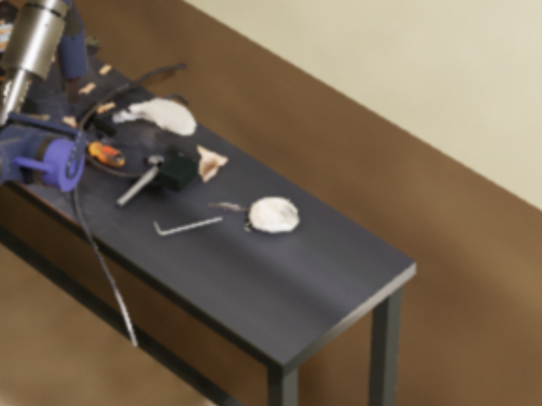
Question: Can you tell how far the white cotton wad at (281,215) is from the camera? Reply in plain English.
Answer: The camera's distance to the white cotton wad at (281,215) comes out to 2.67 m.

Question: i need the depth for the white crumpled wad at (172,113)
Reply in plain English.
Answer: Seen from the camera, the white crumpled wad at (172,113) lies at a depth of 2.88 m.

Question: For this image, determine the depth of the dark block at (185,170). Reply in plain English.
Answer: The dark block at (185,170) sits 2.75 m from the camera.

